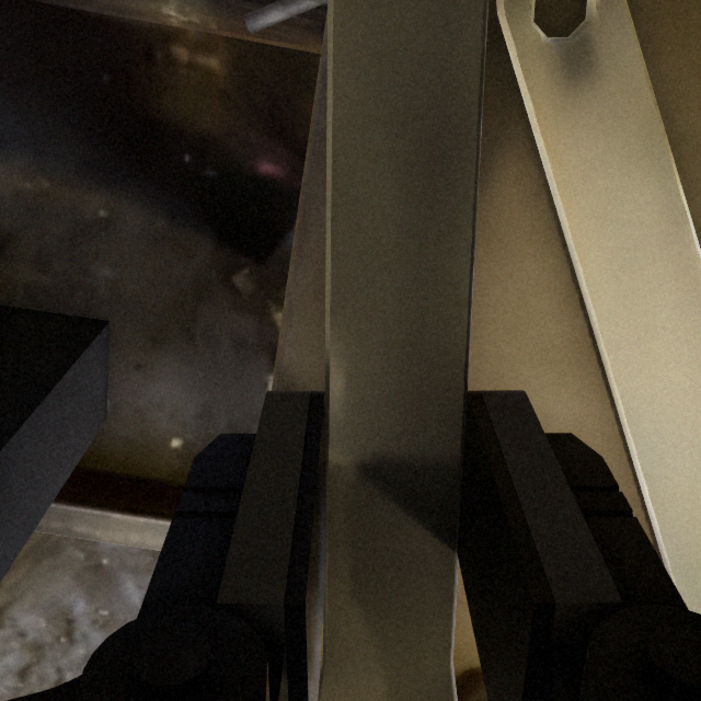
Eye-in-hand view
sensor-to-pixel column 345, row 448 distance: 9.0 cm
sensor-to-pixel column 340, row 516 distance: 9.4 cm
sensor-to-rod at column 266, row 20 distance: 64.9 cm
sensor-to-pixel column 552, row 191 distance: 10.9 cm
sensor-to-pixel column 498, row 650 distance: 7.1 cm
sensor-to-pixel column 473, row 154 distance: 7.7 cm
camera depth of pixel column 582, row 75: 10.1 cm
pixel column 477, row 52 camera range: 7.3 cm
